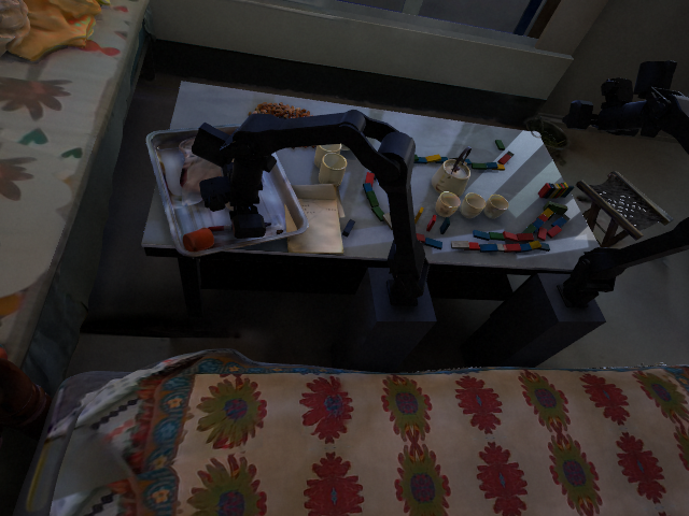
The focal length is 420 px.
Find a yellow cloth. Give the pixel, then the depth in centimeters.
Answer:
(73, 22), 131.3 centimeters

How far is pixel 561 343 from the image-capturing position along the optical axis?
1128mm

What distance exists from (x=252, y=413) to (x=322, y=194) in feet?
1.77

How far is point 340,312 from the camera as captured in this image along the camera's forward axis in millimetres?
1423

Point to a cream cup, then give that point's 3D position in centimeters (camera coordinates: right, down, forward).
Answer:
(336, 171), at (-2.0, -21.7, 104.1)

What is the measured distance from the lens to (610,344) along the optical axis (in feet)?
5.25

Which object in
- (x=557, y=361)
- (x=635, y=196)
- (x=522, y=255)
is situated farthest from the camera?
(x=635, y=196)

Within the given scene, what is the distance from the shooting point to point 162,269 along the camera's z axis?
1370mm

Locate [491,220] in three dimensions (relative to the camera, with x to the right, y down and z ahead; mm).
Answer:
(409, -103, 1157)

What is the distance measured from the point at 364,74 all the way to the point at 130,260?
142.2 cm

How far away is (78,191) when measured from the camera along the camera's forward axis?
1.00 metres

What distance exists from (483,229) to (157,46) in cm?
166.8

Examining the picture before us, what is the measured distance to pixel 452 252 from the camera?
3.465 ft

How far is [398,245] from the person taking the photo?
31.59 inches

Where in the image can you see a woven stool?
(614,185)

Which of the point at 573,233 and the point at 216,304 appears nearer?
the point at 573,233

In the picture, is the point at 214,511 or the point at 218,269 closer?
the point at 214,511

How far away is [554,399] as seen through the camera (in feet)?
3.14

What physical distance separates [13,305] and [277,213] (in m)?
0.56

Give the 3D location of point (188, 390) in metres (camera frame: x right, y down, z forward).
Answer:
(-0.290, 0.248, 0.775)
